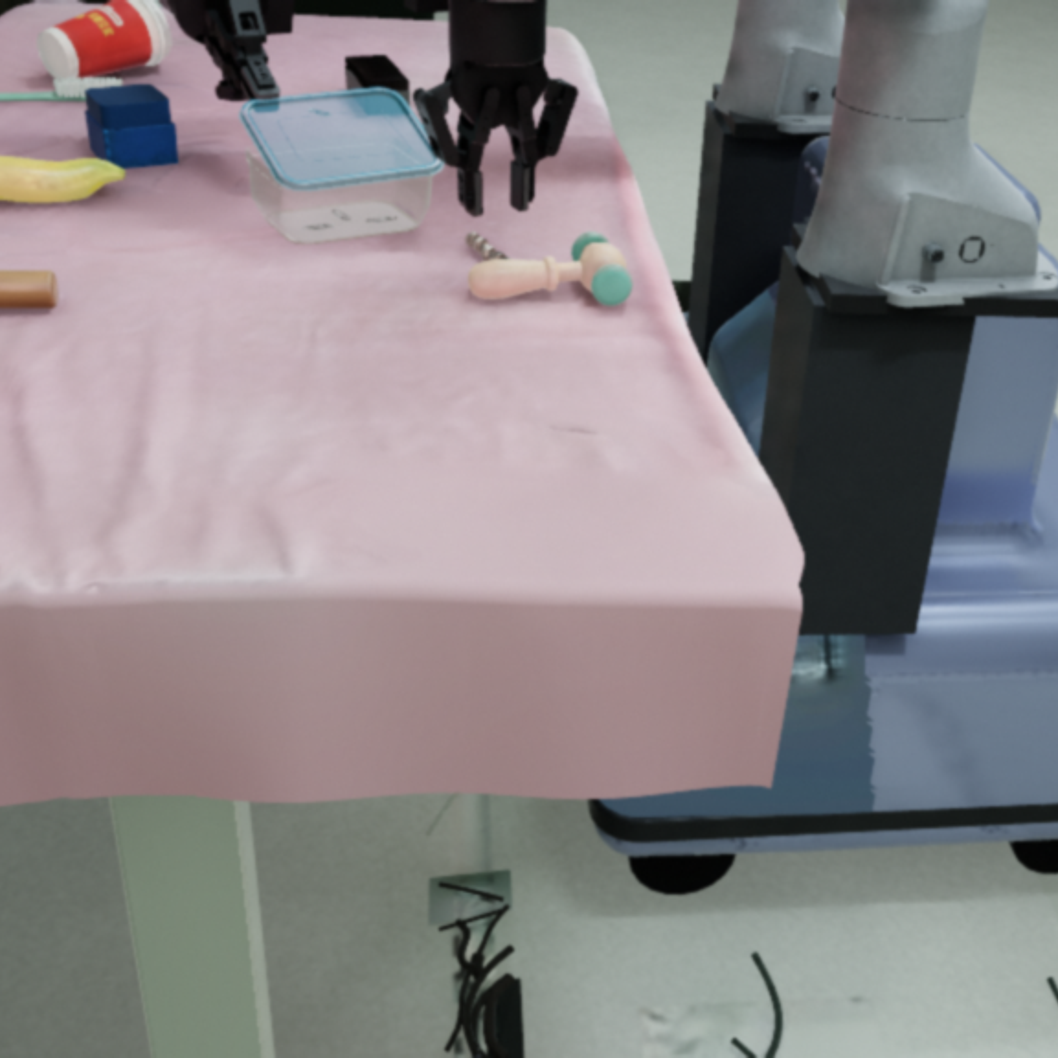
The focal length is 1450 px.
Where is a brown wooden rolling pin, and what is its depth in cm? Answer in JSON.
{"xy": [13, 292], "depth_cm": 105.3}
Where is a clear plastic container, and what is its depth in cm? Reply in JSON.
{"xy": [311, 213], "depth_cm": 119.9}
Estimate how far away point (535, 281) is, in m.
1.145
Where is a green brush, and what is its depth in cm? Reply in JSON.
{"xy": [72, 85], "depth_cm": 151.8}
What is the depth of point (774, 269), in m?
1.711
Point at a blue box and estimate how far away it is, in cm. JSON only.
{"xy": [112, 116], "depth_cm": 132.7}
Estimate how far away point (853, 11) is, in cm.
113.5
